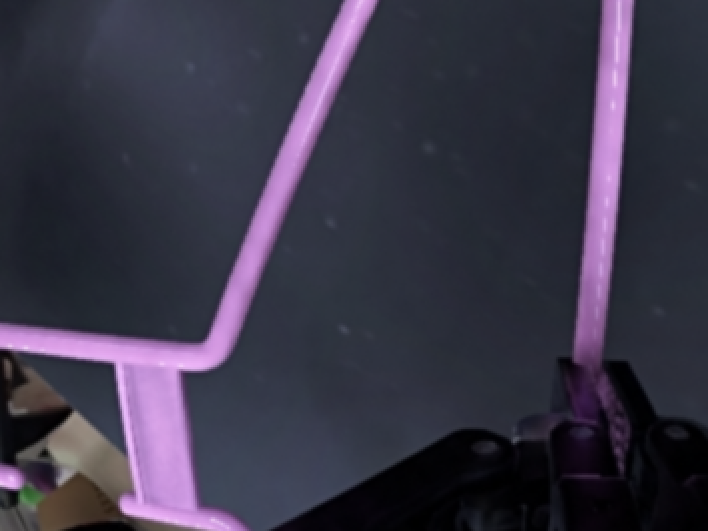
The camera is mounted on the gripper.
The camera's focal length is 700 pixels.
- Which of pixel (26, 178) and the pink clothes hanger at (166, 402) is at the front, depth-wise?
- The pink clothes hanger at (166, 402).
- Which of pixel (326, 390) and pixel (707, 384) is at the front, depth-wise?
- Pixel (707, 384).
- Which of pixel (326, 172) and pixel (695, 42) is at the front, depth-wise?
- Pixel (695, 42).
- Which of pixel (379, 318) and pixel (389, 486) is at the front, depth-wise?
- Pixel (389, 486).
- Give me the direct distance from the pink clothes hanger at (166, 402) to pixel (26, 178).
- 16.6 inches.
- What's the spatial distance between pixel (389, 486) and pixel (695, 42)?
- 10.1 inches.
